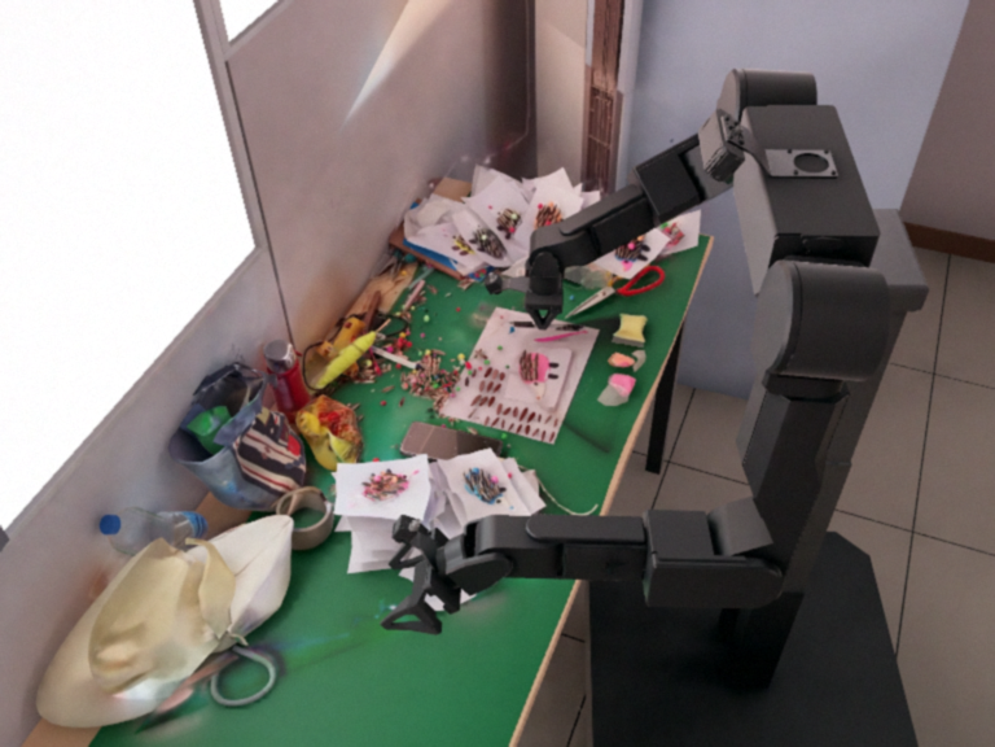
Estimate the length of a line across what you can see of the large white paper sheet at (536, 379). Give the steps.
Actual span ~ 21.6 cm
Edge pixels: (471, 352), (573, 394)
Span in the image = sqrt((573 - 471)**2 + (394 - 352)**2) = 110 px
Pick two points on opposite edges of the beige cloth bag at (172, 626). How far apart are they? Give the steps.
Actual span ~ 17.8 cm
Edge pixels: (128, 561), (199, 665)
Span in the image = sqrt((199 - 128)**2 + (665 - 561)**2) = 126 px
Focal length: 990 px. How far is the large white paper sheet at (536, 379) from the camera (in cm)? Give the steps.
Distance = focal length * actual span / span in the image = 990 * 21.6 / 110 = 194.4 cm
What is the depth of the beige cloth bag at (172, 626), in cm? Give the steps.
Distance = focal length * actual span / span in the image = 990 * 17.8 / 126 = 139.9 cm
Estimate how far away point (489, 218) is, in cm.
200.7
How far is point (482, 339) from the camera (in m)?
1.903
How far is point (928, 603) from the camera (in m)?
2.332
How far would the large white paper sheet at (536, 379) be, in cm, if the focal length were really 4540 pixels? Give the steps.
Distance = focal length * actual span / span in the image = 4540 * 21.6 / 110 = 891.5 cm
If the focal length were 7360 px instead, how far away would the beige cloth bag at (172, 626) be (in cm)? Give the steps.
Distance = focal length * actual span / span in the image = 7360 * 17.8 / 126 = 1039.7 cm
